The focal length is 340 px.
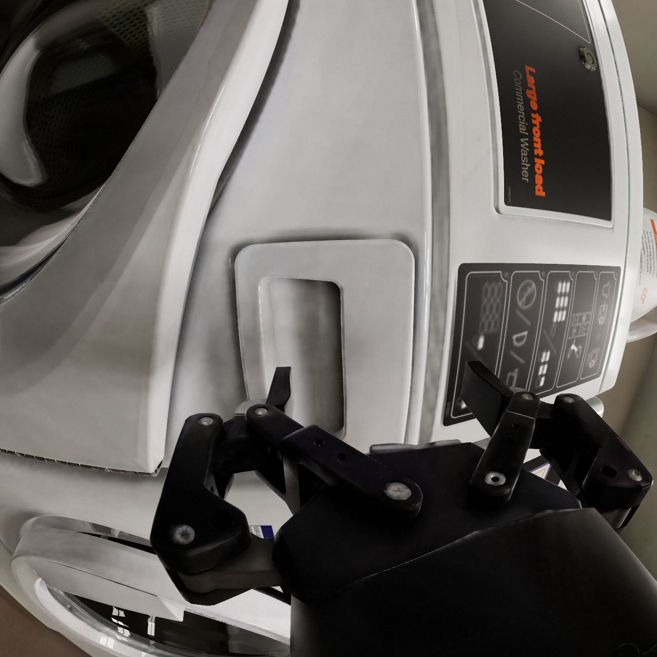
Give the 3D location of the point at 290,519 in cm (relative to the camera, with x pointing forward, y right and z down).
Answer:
(7.2, -0.9, 4.6)

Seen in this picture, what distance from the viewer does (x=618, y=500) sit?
0.06m

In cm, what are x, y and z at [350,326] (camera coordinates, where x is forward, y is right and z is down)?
(17.5, 1.1, -0.1)

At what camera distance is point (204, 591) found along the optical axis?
0.06 m

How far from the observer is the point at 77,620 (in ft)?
1.01

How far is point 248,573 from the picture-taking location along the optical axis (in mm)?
62

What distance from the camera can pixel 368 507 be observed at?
7.1cm

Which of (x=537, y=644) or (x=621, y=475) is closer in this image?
(x=537, y=644)

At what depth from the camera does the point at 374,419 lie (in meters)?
0.19

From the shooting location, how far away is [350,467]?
3.14 inches

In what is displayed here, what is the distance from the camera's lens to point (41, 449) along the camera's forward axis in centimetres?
17.3

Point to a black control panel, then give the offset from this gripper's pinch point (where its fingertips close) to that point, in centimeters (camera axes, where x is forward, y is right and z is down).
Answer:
[556,104], offset (-0.9, 13.4, -17.8)

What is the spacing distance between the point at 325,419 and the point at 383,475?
5.08 inches

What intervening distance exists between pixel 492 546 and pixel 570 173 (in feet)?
0.82

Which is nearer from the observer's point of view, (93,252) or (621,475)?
(621,475)

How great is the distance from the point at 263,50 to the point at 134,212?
9.8cm

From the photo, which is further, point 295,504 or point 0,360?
point 0,360
